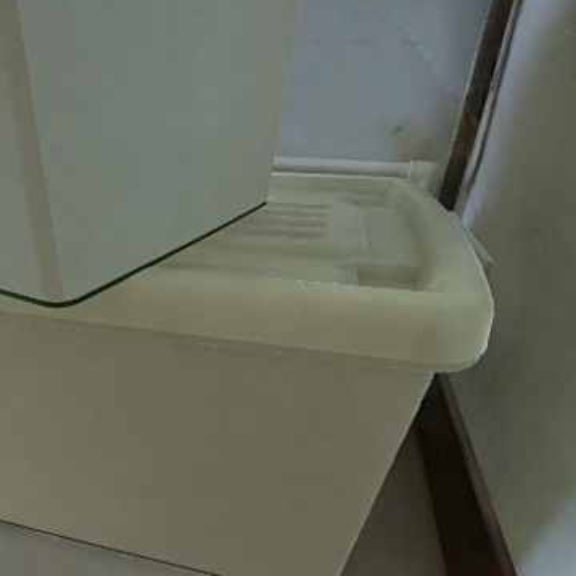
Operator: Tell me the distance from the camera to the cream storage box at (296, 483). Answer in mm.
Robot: 381
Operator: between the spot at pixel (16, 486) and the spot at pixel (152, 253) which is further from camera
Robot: spot at pixel (16, 486)
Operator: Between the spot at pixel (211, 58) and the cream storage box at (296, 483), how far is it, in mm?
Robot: 332
